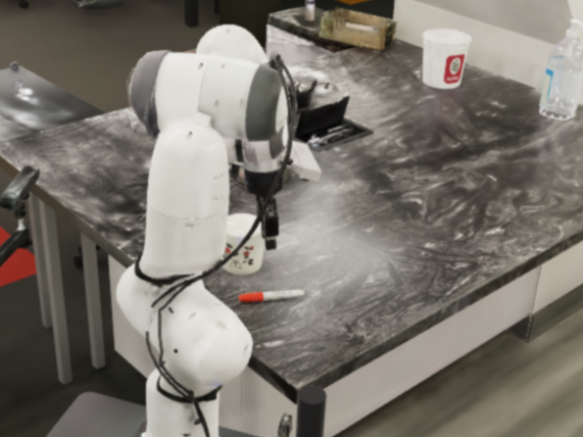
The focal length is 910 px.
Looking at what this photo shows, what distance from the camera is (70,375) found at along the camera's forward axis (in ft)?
10.265

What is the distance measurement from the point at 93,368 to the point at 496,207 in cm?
160.5

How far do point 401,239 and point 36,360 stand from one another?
164.3 cm

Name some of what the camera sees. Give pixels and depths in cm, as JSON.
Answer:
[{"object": "brown box", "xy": [360, 32], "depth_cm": 331.5}, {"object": "white container", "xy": [437, 66], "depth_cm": 296.7}, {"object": "clear plastic bottle", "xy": [570, 54], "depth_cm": 271.7}]

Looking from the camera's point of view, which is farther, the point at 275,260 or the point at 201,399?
the point at 275,260

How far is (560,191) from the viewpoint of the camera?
2403mm

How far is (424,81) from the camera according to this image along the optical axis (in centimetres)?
303.8

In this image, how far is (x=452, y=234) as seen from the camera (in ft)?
7.180

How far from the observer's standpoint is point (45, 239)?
2.851 meters

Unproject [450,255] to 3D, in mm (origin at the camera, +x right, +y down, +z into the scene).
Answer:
(367, 86, 2104)

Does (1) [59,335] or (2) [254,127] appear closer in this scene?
(2) [254,127]

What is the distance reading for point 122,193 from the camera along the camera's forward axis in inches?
90.58

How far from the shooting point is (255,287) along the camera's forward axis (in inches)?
77.18

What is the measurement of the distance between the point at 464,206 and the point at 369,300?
0.506 metres

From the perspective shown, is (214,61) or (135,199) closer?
(214,61)

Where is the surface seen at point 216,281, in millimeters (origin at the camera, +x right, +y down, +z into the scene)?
(-161, 135, 1975)

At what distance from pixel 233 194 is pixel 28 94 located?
0.910m

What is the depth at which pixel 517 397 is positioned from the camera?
3.157m
